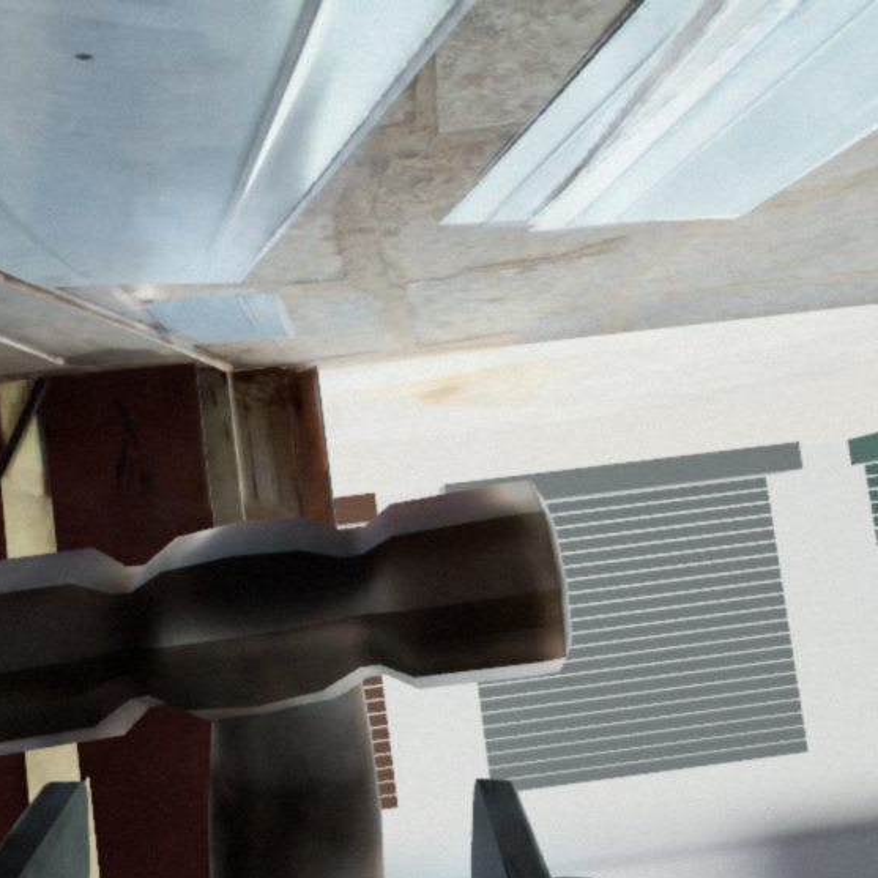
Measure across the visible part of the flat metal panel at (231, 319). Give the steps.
Real span ≈ 19.7 cm
Endpoints: (157, 324), (278, 316)
Span in the image = √((278 − 157)² + (324 − 316)²) = 121 px
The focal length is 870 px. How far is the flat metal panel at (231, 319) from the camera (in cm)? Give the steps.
Distance = focal length × real span ÷ span in the image = 870 × 19.7 ÷ 121 = 141.6 cm
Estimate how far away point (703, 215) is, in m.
1.191
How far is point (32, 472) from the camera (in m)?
1.669
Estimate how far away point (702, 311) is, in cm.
179.7
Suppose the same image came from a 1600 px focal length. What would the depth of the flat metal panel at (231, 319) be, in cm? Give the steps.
Distance = focal length × real span ÷ span in the image = 1600 × 19.7 ÷ 121 = 260.5 cm
